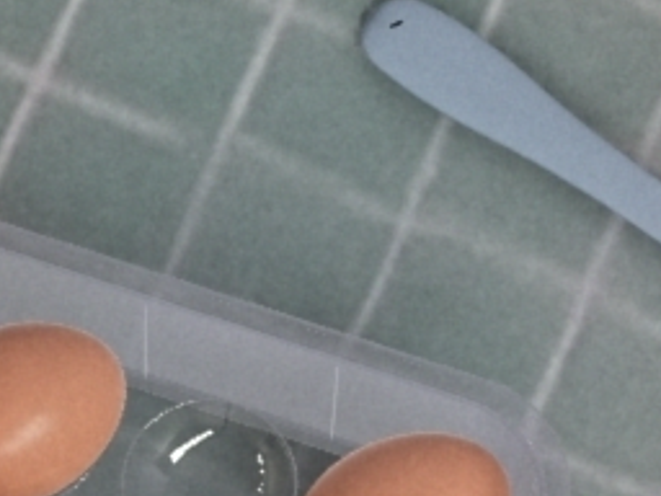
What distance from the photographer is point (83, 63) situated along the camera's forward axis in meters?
1.414

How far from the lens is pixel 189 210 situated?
4.606ft

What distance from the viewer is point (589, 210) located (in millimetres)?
1404

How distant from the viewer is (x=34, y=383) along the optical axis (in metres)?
1.341

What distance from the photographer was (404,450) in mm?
1336

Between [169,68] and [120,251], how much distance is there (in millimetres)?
48

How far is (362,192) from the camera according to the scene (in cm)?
140.5

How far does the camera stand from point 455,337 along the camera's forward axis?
1.395 meters

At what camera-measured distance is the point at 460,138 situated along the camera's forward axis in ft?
4.622

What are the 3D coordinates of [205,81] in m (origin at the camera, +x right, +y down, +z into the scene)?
(-0.031, -0.041, 1.413)

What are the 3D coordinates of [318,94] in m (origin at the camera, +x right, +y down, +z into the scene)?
(-0.003, -0.038, 1.412)

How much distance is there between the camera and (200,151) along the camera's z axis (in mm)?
1408

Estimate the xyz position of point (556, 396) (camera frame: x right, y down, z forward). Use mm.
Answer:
(54, 36, 1391)

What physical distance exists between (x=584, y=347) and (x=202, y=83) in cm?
11.4

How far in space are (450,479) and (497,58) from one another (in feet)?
0.416

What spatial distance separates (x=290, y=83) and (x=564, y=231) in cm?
7.6
